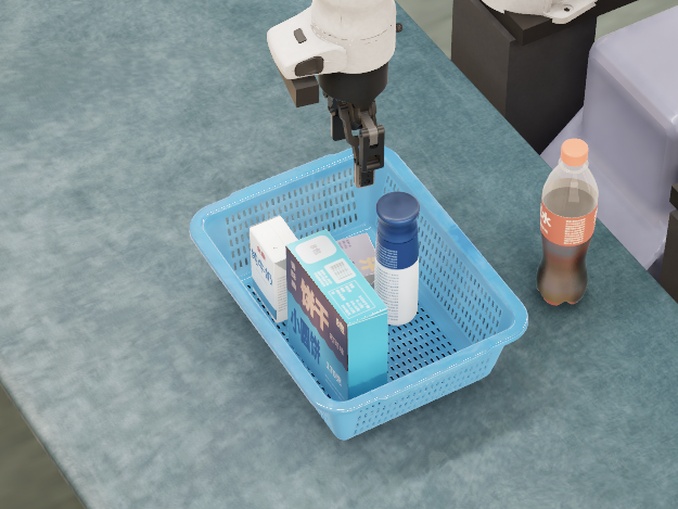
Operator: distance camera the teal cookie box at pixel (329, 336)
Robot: 2.3 metres
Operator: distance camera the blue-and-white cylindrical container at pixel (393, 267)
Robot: 2.4 metres
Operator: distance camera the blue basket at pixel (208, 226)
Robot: 2.5 metres
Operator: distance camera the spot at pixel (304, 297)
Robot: 2.4 metres
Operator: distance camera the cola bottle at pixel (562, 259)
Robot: 2.5 metres
